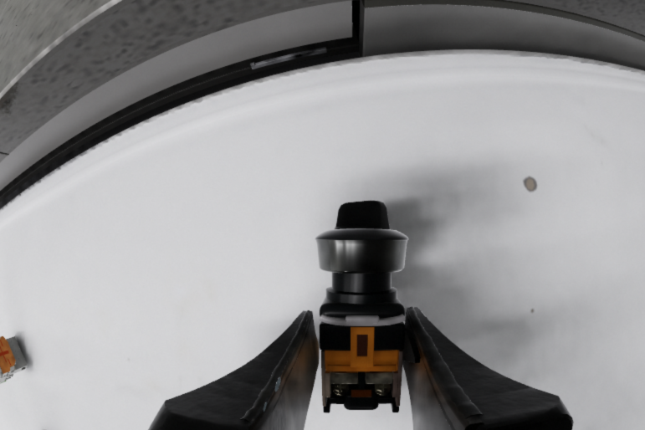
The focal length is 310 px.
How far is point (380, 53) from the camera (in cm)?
16.5
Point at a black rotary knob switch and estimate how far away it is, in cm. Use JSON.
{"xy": [367, 378], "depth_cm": 9.6}
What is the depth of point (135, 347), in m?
0.151
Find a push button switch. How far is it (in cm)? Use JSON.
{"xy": [22, 358], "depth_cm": 15.0}
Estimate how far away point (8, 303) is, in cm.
15.4
